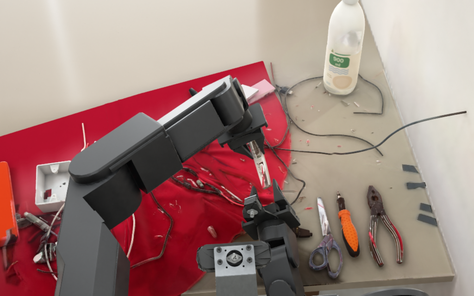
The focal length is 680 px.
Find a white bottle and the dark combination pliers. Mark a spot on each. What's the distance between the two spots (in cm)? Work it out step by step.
White bottle: pixel (347, 23), depth ≈ 160.0 cm
Dark combination pliers: pixel (379, 208), depth ≈ 147.8 cm
Difference in the image plane ≈ 42.8 cm
Depth difference = 160.0 - 147.8 = 12.2 cm
Straight-line distance = sqrt(difference in the image plane^2 + depth difference^2) = sqrt(42.8^2 + 12.2^2) = 44.5 cm
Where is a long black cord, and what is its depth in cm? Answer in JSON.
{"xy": [341, 153], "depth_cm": 143.8}
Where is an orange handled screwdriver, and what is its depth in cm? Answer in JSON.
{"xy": [352, 245], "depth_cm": 138.5}
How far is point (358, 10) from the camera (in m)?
1.60
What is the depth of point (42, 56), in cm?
188.1
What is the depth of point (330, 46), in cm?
166.9
